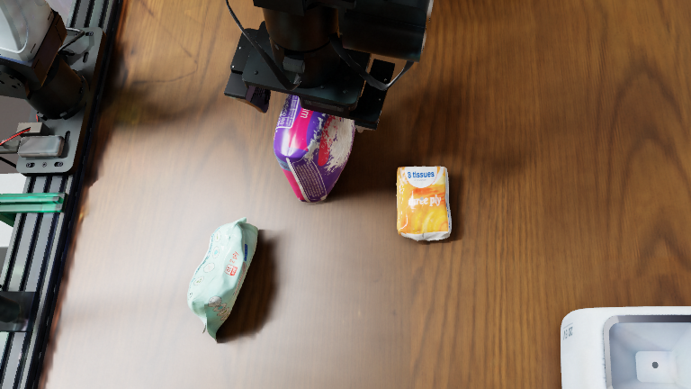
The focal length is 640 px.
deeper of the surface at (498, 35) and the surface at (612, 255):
surface at (498, 35)
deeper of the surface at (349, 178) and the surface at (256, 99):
surface at (349, 178)
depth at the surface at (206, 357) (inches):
25.6
